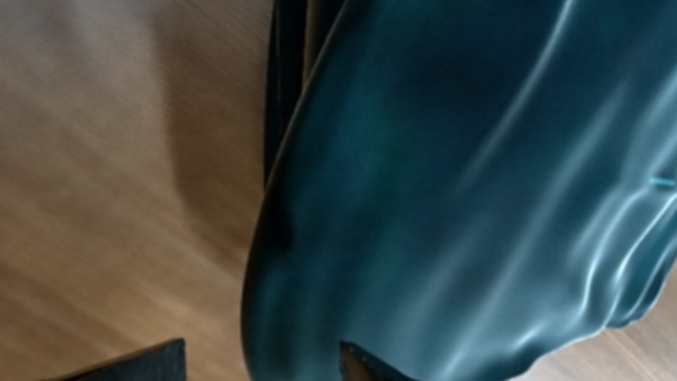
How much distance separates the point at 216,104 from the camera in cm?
17.5

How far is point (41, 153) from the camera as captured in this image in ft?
0.560

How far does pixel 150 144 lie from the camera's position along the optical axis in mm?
178

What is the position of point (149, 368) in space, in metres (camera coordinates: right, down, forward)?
(-0.040, 0.037, 0.060)

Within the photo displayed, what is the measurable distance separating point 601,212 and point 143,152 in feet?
0.764

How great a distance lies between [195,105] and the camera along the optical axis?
17.4 centimetres

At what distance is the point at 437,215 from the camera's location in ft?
0.334

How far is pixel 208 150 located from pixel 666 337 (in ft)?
1.252

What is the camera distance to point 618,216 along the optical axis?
164 millimetres

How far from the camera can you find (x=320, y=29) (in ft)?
0.283

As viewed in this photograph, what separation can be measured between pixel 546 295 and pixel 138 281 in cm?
25.1

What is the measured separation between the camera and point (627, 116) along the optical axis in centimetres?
11.8

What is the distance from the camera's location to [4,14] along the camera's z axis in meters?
0.145

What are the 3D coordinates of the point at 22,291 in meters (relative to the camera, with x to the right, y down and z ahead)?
(-0.234, 0.074, 0.202)

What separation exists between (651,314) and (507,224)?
24.7cm

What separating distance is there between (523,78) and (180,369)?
116 mm

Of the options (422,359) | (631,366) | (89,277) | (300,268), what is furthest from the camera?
(631,366)

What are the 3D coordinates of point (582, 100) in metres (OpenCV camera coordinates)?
(0.069, -0.026, 0.102)

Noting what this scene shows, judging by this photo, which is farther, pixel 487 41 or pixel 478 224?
pixel 478 224

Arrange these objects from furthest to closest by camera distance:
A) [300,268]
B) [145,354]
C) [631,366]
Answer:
[631,366] > [300,268] > [145,354]

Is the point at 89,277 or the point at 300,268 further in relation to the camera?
the point at 89,277

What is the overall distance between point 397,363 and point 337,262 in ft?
0.246

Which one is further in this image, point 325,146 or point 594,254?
point 594,254
